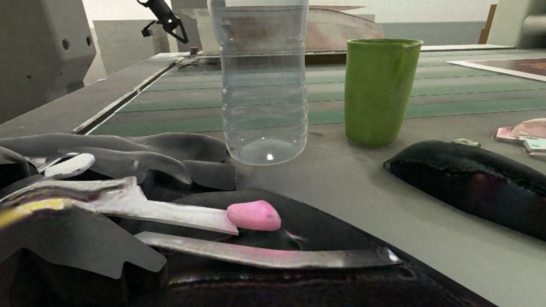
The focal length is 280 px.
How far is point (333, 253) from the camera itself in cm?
14.5

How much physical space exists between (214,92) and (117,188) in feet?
1.285

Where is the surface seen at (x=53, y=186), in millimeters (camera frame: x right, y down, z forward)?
(-115, 17, 151)

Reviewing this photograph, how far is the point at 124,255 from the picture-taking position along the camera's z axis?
0.412ft

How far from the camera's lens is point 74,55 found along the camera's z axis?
718mm

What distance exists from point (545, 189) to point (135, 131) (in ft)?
1.263

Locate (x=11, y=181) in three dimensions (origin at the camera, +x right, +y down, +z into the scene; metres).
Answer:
(-0.147, 0.016, 0.162)

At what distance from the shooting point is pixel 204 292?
0.125 metres

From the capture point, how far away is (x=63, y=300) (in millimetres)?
127

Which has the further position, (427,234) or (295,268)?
(427,234)

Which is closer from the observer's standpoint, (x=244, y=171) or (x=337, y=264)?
(x=337, y=264)

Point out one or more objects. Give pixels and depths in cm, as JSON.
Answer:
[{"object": "clear water bottle", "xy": [267, 128], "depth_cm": 23.7}, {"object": "green cup", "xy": [393, 66], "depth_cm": 24.3}, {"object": "black pouch", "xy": [470, 177], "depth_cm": 18.6}, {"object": "thin strip", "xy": [231, 253], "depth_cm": 14.0}]

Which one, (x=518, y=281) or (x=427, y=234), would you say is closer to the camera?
(x=518, y=281)

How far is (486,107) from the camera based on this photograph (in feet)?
1.318

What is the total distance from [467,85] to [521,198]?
461mm

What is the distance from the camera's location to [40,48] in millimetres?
658

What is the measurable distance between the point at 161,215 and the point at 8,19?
2.560 ft

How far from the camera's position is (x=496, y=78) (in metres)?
0.596
